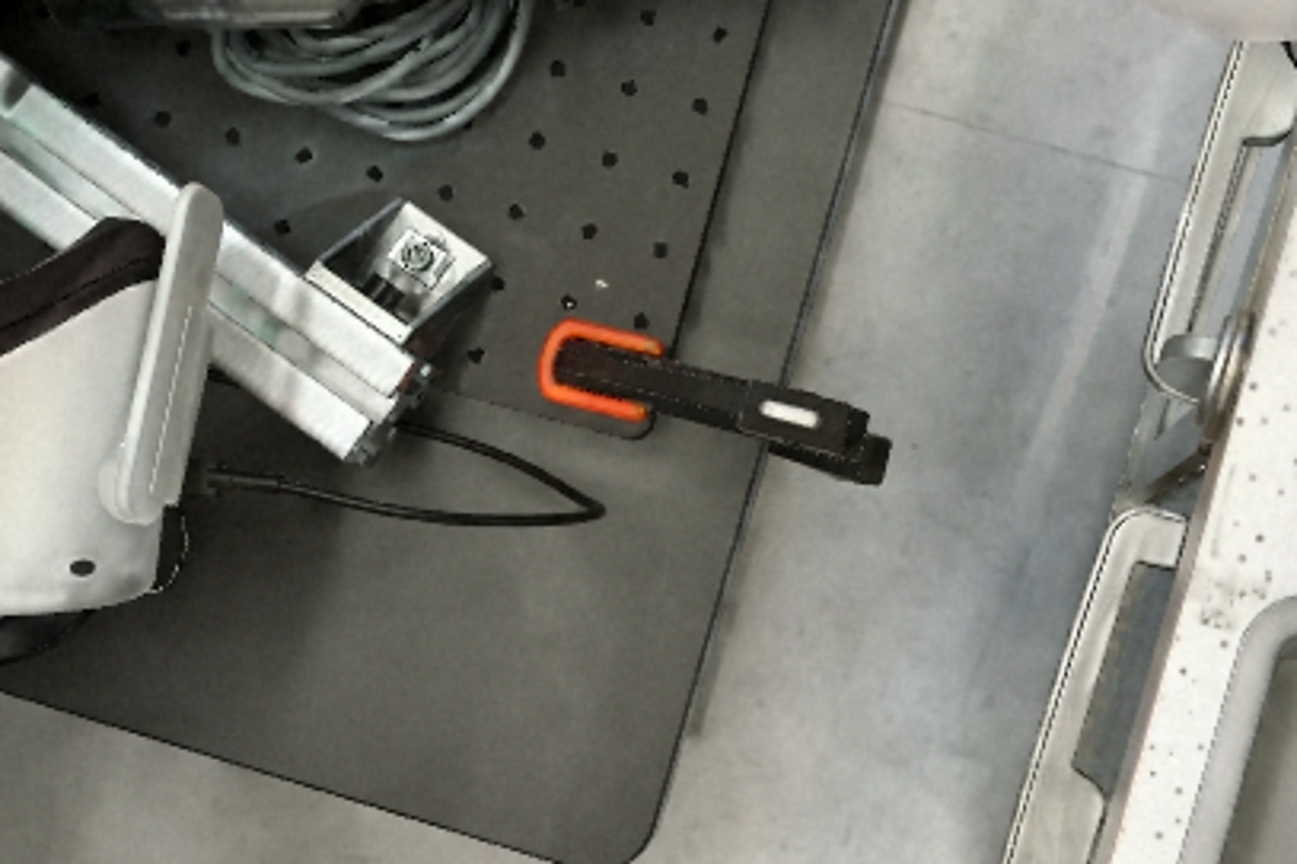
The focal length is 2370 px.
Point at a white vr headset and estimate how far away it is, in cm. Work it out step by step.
Position in the image: (58, 380)
Endpoints: (31, 268), (31, 614)
Size in the image = 614 − 268 = 346 px
Real size ≈ 9.6 cm
Depth = focal length × real size ÷ size in the image = 2370 × 9.6 ÷ 346 = 65.8 cm
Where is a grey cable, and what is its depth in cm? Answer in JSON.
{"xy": [266, 71], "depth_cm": 78.3}
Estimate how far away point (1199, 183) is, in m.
1.07
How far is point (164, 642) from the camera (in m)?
0.80
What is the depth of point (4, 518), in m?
0.65
